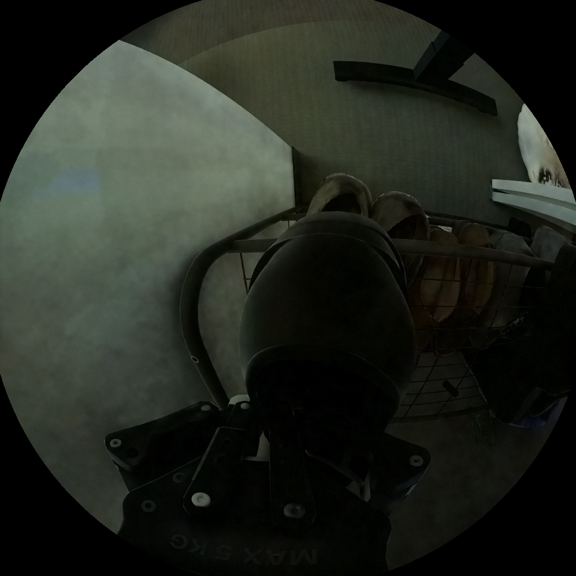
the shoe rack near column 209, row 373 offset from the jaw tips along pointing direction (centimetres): 1.5
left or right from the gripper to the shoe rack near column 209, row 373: left
